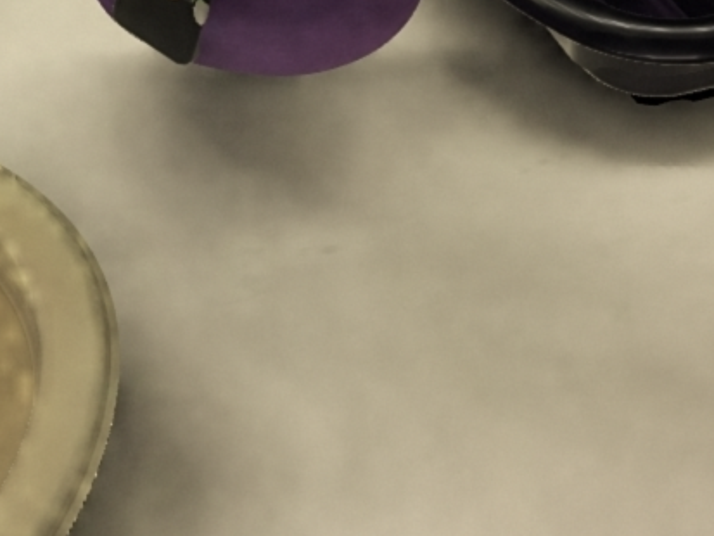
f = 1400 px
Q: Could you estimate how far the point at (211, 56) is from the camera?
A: 31.0 centimetres
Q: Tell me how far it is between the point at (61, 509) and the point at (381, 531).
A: 6.8 centimetres
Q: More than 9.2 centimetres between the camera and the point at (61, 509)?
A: Yes
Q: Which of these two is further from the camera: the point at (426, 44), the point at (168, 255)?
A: The point at (426, 44)
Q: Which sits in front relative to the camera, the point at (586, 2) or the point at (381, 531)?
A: The point at (381, 531)
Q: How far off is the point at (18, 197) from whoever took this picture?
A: 27.2 centimetres
